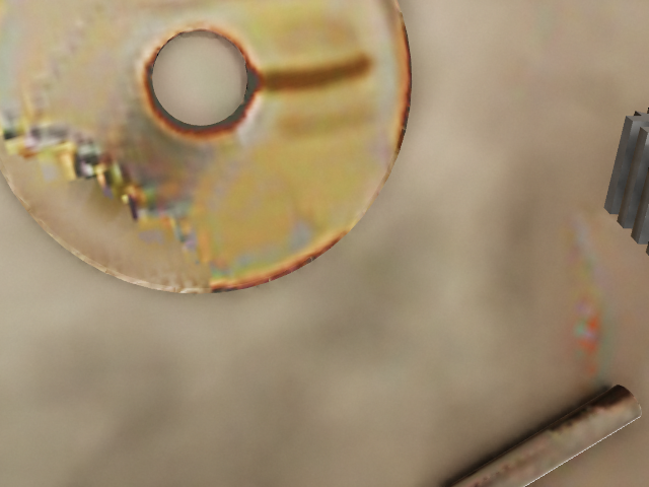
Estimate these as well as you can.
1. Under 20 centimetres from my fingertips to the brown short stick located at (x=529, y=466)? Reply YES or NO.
YES
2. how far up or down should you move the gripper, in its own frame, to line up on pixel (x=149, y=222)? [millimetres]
down by 21 millimetres
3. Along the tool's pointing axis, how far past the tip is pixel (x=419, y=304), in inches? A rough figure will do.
1 inch
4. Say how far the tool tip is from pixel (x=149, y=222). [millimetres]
36 millimetres
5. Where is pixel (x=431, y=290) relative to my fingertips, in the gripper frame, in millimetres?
right by 32 millimetres, down by 35 millimetres, forward by 26 millimetres
